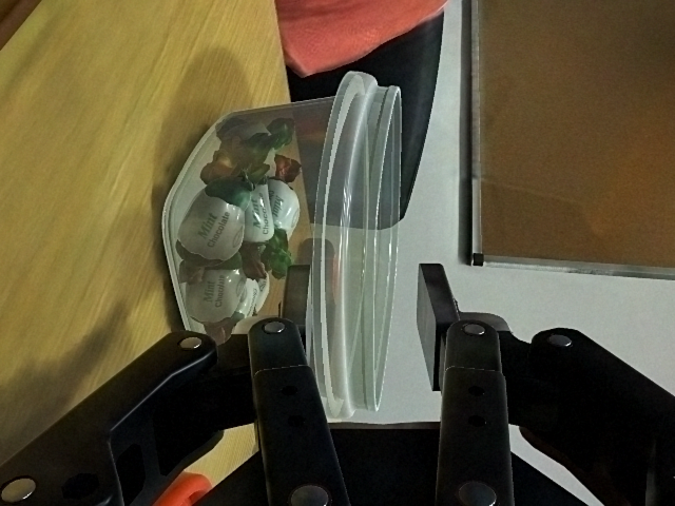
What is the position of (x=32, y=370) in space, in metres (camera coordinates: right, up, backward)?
(-0.072, -0.028, -0.151)

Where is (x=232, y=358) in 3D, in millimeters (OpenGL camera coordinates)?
(-24, -24, -147)

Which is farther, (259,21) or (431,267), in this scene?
(259,21)

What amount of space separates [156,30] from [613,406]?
0.170m

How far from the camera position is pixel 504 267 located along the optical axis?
1.224 meters

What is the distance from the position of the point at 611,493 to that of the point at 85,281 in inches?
5.38

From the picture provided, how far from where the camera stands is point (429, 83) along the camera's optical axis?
2.194ft

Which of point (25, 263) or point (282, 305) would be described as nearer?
point (25, 263)

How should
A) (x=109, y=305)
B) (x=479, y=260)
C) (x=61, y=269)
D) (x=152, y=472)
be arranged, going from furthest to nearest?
(x=479, y=260), (x=109, y=305), (x=61, y=269), (x=152, y=472)

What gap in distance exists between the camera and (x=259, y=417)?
0.379 feet

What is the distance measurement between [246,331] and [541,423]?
0.073m

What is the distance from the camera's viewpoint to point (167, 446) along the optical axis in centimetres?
14.6

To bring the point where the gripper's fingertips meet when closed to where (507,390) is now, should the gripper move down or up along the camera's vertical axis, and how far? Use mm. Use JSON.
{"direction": "down", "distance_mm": 19}

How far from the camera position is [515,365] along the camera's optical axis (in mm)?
145

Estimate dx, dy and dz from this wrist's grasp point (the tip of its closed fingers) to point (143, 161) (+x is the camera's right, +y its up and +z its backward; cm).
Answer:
(-6.9, 4.1, -0.5)

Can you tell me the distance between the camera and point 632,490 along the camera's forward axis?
0.129 meters

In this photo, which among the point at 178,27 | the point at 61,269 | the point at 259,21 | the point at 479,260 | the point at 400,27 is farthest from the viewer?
the point at 479,260

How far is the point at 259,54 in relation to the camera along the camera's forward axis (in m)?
0.319

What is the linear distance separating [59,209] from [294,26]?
17.00 inches

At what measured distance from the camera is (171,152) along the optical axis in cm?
22.1

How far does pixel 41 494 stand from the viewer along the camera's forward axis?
102 mm

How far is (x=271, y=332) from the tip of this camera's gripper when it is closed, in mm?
55

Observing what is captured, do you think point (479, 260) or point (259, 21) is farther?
point (479, 260)

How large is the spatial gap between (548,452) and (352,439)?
54 mm

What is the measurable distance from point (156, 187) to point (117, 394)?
0.329 feet

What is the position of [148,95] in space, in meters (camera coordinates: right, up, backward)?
(-0.059, 0.050, -0.201)

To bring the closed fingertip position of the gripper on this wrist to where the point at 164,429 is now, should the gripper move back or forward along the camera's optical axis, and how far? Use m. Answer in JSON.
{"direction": "back", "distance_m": 0.049}
